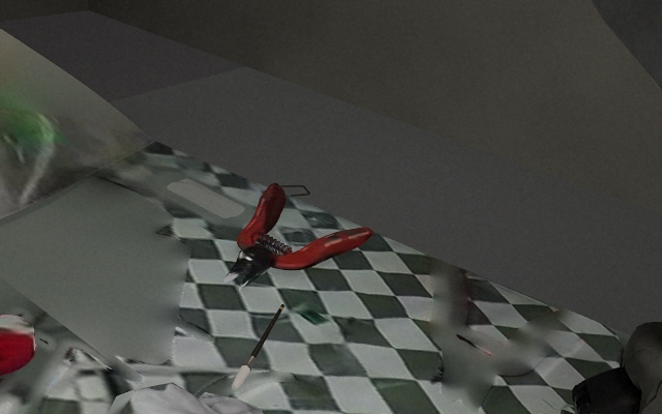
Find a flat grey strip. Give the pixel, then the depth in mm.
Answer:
[194,195], 610 mm

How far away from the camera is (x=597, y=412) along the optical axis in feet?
0.973

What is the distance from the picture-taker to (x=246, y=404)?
389 mm

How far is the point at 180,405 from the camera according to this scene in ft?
1.189

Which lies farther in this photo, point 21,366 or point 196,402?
point 21,366

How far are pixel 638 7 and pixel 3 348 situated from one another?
0.414 metres

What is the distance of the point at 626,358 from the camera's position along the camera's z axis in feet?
0.975

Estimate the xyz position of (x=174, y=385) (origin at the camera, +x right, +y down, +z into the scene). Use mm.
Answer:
(-98, 112, 381)

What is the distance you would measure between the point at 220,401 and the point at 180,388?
1.05 inches

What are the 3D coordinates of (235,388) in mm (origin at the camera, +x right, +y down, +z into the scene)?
(-64, 121, 403)

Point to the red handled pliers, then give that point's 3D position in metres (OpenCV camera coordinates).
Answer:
(314, 254), at (-0.014, 0.042, 0.534)

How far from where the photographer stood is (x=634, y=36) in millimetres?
276

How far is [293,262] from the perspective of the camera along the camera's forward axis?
52.1 centimetres

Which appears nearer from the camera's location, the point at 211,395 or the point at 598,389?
the point at 598,389

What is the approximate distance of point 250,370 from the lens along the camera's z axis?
41.9cm

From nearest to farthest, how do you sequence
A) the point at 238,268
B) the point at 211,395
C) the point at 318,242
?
the point at 211,395 → the point at 238,268 → the point at 318,242

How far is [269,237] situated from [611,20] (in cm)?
34.3

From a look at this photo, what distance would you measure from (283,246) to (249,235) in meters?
0.035

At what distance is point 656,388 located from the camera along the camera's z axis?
0.276 metres
